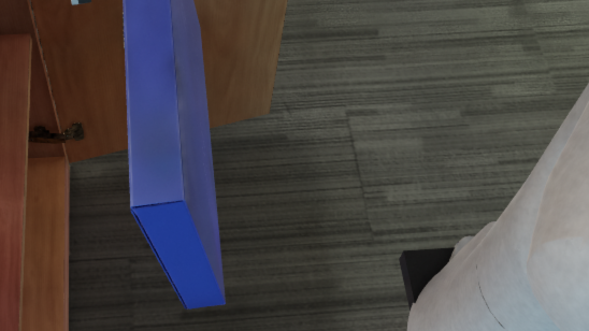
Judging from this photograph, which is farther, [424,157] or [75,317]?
[424,157]

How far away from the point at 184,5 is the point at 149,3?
4.55 inches

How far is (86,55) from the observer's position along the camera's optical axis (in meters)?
1.426

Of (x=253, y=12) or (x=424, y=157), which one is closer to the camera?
(x=253, y=12)

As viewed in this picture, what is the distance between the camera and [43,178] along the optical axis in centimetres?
165.9

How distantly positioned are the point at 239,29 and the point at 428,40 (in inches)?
26.17

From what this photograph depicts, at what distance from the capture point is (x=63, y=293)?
1.548m

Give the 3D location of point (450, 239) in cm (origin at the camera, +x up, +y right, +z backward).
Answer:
(-15.1, 32.0, -178.1)

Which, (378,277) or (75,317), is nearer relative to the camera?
(75,317)

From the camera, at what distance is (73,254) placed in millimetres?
1666

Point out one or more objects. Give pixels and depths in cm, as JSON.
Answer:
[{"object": "blue folder", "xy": [169, 67], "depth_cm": 61.0}]

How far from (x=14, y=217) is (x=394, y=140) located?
0.954 m

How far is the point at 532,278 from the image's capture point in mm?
398

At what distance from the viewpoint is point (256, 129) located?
1860 millimetres

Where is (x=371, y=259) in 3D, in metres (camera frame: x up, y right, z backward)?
(-0.191, 0.154, -1.738)

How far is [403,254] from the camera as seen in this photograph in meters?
0.748

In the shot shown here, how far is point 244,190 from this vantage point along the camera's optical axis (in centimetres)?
178.2

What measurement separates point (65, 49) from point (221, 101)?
16.01 inches
